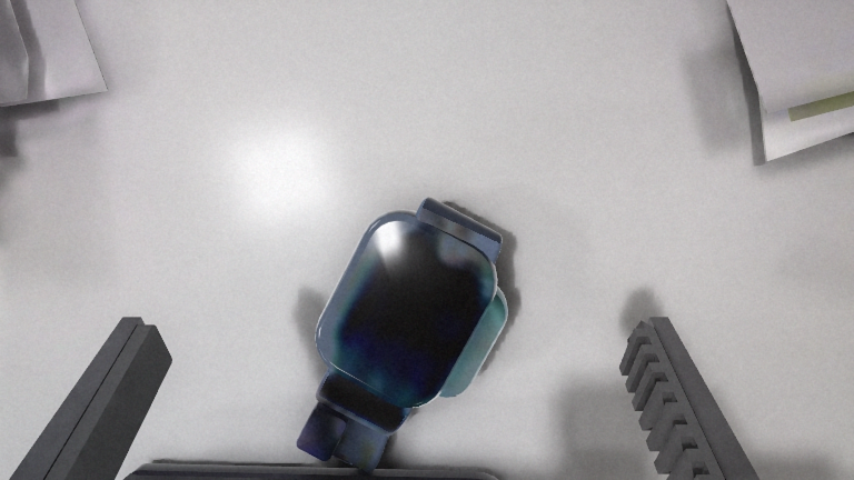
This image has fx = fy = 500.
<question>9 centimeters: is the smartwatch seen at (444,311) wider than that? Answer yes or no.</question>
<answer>no</answer>
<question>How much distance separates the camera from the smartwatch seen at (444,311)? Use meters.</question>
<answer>roughly 0.13 meters</answer>
